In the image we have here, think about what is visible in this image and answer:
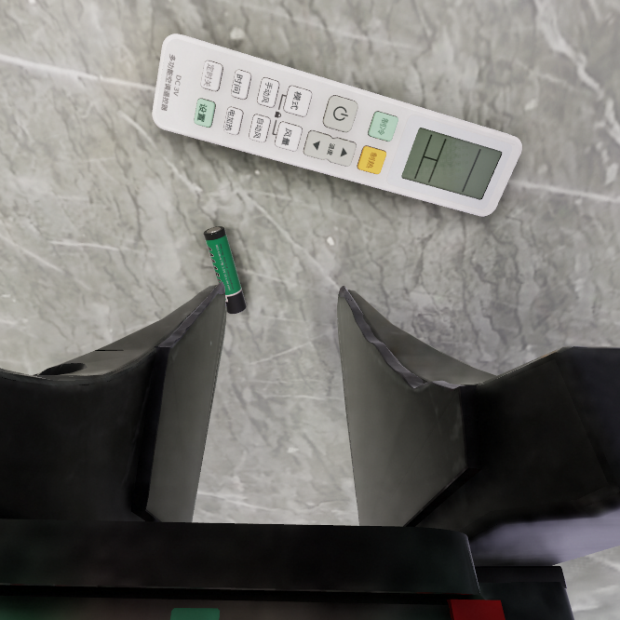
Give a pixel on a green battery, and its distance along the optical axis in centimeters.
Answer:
(223,273), 21.1 centimeters

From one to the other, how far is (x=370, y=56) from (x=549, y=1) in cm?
7.5

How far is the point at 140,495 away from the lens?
0.082 m

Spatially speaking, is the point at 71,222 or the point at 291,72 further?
the point at 71,222

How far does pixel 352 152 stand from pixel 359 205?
3.7cm

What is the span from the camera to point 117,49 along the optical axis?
0.560 feet

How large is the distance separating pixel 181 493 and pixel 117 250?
0.143 metres

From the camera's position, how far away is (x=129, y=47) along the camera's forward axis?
170 millimetres

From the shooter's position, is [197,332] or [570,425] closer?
[570,425]

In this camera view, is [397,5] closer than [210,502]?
Yes

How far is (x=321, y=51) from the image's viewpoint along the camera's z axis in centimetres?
17.6

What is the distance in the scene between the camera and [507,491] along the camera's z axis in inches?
1.75

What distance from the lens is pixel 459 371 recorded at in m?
0.077

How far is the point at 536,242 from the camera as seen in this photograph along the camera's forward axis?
22.5 cm

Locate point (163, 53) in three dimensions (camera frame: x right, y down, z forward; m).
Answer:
(-0.055, -0.096, 0.156)

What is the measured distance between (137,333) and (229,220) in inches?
4.83

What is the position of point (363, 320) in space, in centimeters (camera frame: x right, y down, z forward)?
(1.3, 0.2, 11.3)

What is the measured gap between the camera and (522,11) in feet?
0.569

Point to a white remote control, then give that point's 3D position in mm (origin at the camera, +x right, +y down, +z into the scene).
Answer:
(280, 98), at (-11, -83, 166)
